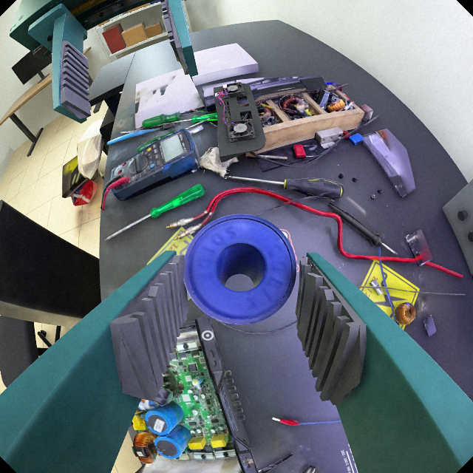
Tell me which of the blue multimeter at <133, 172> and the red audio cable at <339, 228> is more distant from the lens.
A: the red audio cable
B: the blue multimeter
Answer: B
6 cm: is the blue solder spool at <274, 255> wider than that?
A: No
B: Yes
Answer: A
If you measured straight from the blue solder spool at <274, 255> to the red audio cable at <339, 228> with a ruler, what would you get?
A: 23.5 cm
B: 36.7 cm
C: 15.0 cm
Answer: A
